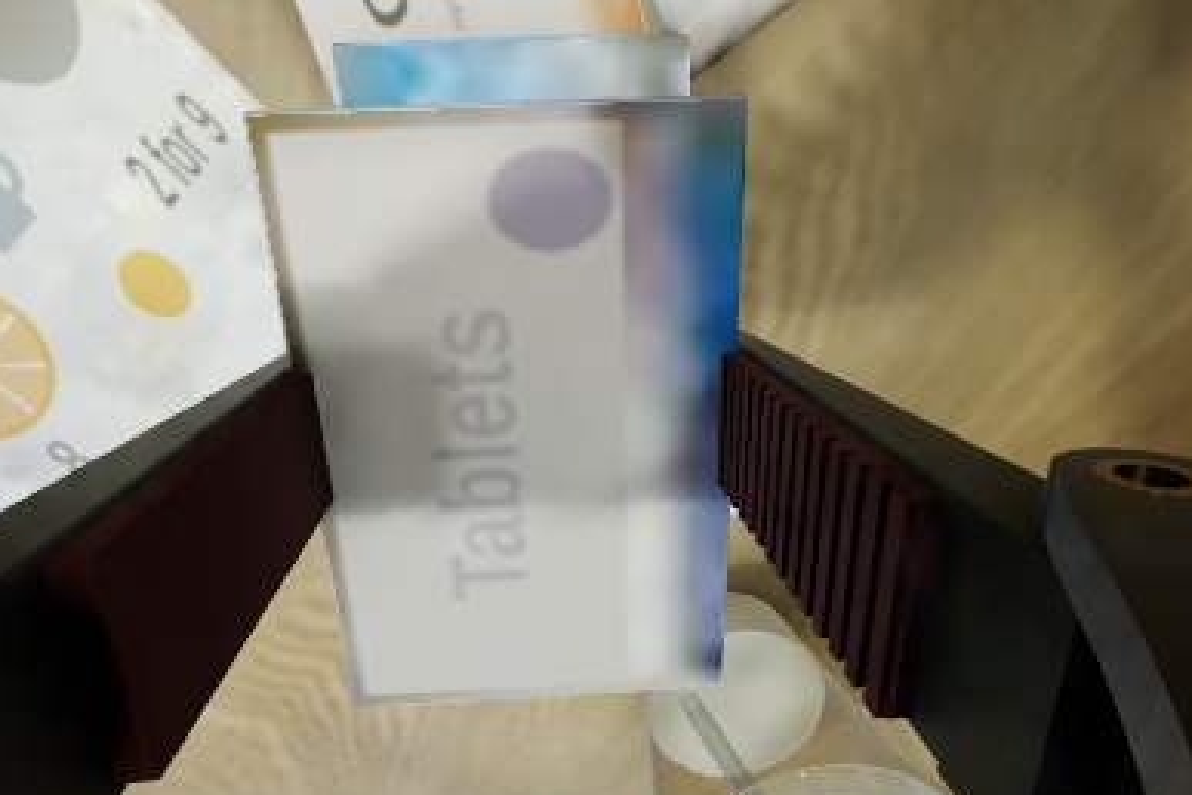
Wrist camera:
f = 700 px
What gripper opening do I need for the flat box at (x=478, y=349) in millimeters? Number only. Answer: 62
wondering how long the flat box at (x=478, y=349) is
In millimeters, please. Number only. Answer: 97
